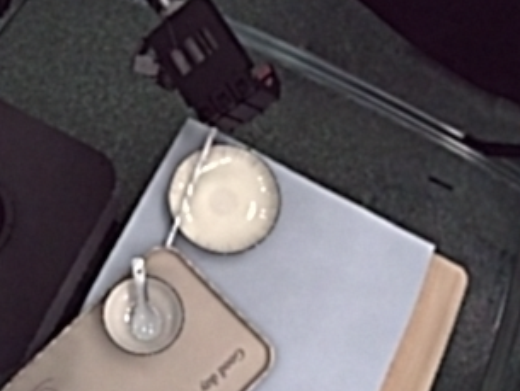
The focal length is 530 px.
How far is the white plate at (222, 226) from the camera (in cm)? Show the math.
Actual span ≈ 17.7 cm
Edge pixels: (214, 252), (255, 153)
Apparent span = √((255 - 214)² + (252 - 153)²) = 107 px
Distance = focal length · actual span / apparent span = 530 · 17.7 / 107 = 87.7 cm
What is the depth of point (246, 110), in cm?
74.0
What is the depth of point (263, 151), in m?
1.594
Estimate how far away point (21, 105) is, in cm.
153.1
